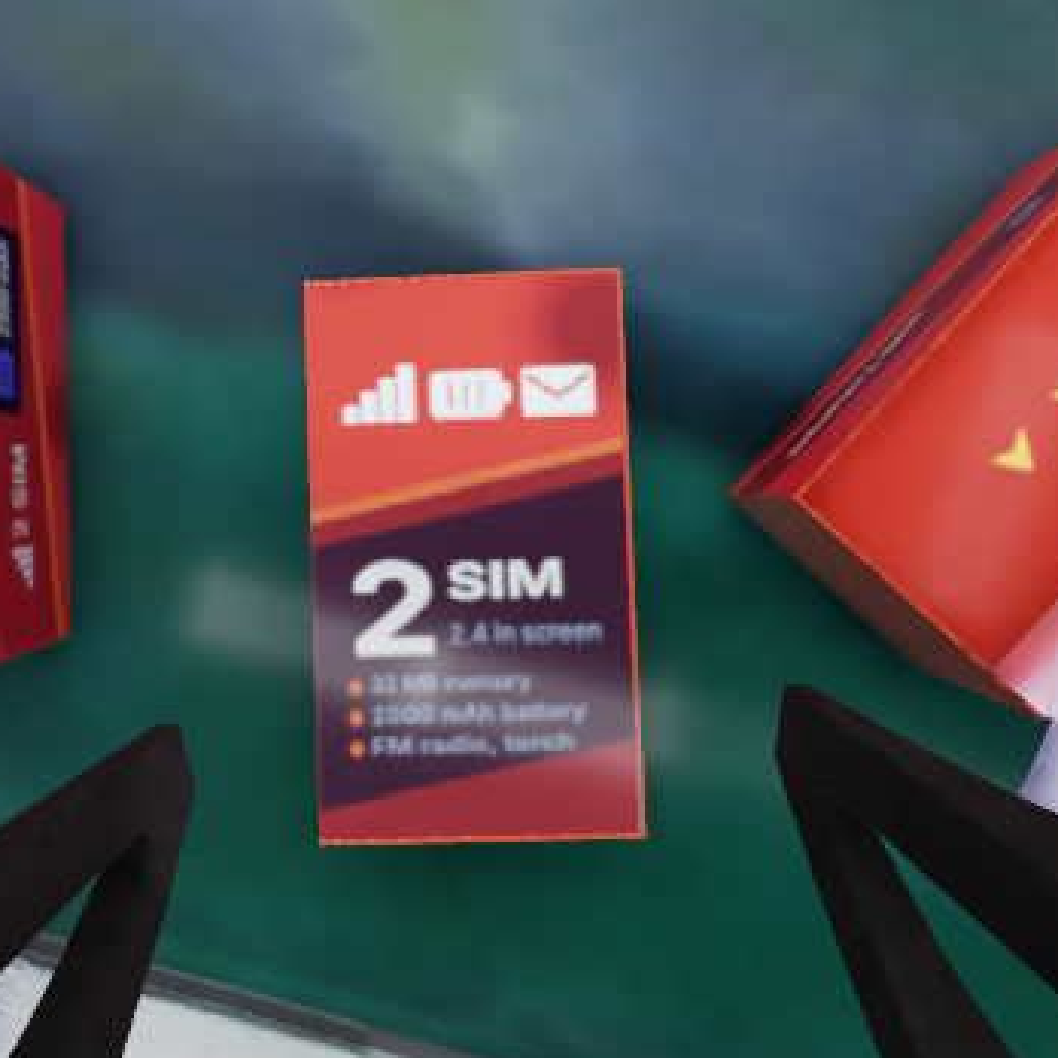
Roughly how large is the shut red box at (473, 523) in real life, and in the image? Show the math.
Physical size ≈ 14.1 cm
Edges: (466, 273), (482, 842)
Apparent size = √((482 − 466)² + (842 − 273)²) = 569 px
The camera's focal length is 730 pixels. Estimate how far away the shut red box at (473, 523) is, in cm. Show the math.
Distance from the camera = focal length × physical size / apparent size = 730 × 14.1 / 569 = 18.1 cm
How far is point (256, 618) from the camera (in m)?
0.235
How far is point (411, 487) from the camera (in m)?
0.181
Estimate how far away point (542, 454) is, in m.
0.181
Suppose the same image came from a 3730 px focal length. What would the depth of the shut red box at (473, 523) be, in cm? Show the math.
Distance from the camera = focal length × physical size / apparent size = 3730 × 14.1 / 569 = 92.4 cm
